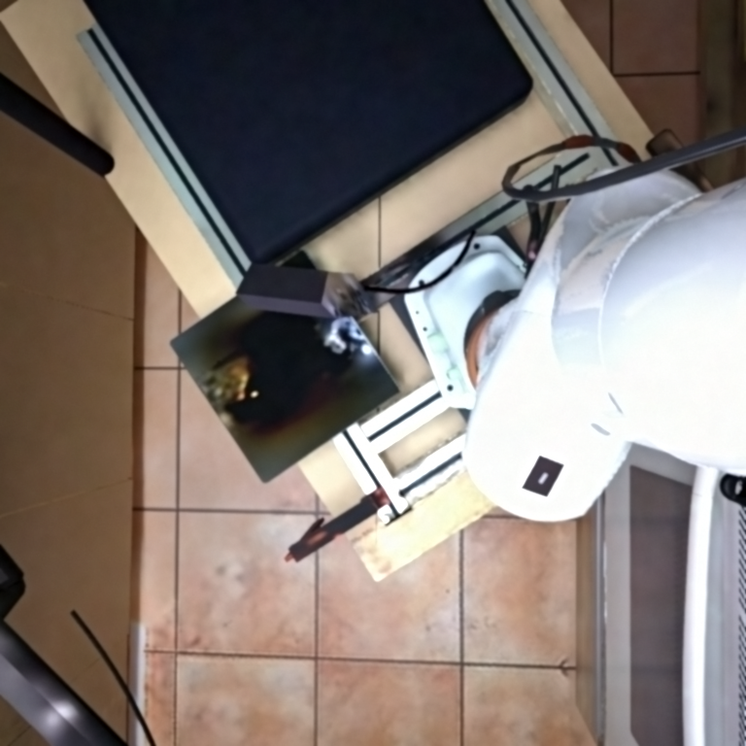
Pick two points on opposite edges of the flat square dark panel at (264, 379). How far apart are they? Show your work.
True size ≈ 20.1 cm
Opposite edges: (215, 413), (353, 319)
Size in pixels = √((353 − 215)² + (413 − 319)²) = 167 px
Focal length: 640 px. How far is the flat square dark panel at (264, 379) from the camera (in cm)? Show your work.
Depth = focal length × true size ÷ size in pixels = 640 × 20.1 ÷ 167 = 77.0 cm
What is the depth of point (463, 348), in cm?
67.8
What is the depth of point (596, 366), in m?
0.264
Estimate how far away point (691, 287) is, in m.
0.191
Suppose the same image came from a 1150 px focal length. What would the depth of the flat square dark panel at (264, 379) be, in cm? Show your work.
Depth = focal length × true size ÷ size in pixels = 1150 × 20.1 ÷ 167 = 138.4 cm
